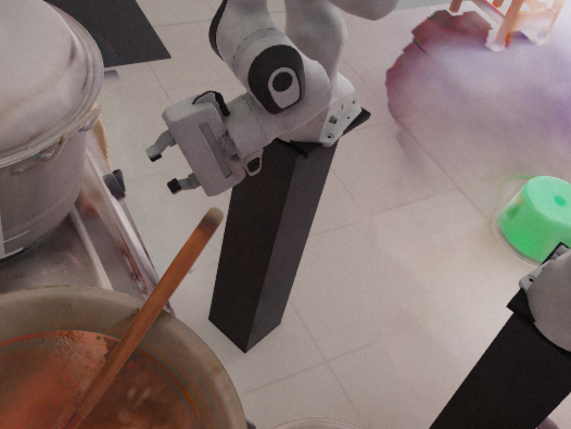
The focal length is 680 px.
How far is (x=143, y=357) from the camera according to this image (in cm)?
73.2

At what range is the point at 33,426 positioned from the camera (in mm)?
689

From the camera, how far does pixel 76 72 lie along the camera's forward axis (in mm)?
769

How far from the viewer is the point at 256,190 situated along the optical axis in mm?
1422

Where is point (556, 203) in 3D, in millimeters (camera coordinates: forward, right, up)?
(2159, 856, 35)

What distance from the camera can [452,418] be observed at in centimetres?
134.4

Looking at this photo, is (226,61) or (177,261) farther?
(226,61)

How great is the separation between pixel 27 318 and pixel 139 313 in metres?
0.122

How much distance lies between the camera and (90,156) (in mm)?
1031

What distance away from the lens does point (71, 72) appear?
0.757 metres

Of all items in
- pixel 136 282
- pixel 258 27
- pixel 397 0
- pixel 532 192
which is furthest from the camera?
pixel 532 192

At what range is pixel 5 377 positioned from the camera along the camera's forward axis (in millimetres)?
711

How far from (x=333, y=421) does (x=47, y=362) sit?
746mm

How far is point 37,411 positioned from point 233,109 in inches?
20.18

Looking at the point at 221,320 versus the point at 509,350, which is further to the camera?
the point at 221,320

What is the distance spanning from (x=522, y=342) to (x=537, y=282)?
102 millimetres

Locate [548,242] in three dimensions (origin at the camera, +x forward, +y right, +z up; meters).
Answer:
(2.152, 0.827, -0.088)
